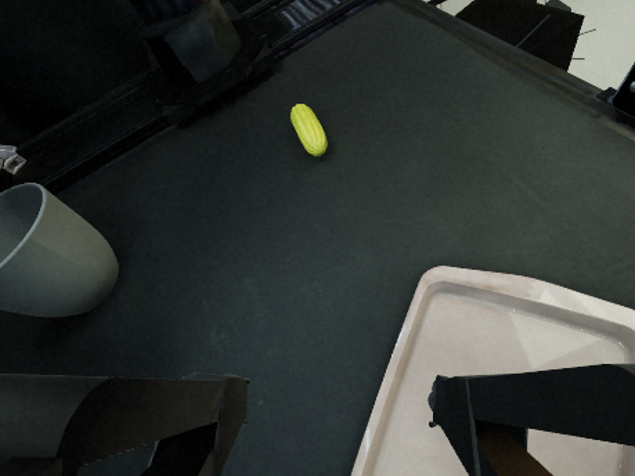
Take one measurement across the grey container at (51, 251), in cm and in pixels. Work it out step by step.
Actual size ≈ 12.3 cm
Edges: (15, 312), (44, 188)
Size in the image = √((44 − 15)² + (312 − 188)²) = 127 px
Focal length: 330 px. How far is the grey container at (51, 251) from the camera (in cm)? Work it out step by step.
Distance from the camera = focal length × actual size ÷ size in the image = 330 × 12.3 ÷ 127 = 32.0 cm
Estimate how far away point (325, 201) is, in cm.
35.5
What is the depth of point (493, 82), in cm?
36.6
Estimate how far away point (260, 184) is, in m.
0.399
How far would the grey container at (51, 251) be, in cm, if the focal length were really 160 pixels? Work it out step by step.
Distance from the camera = focal length × actual size ÷ size in the image = 160 × 12.3 ÷ 127 = 15.5 cm
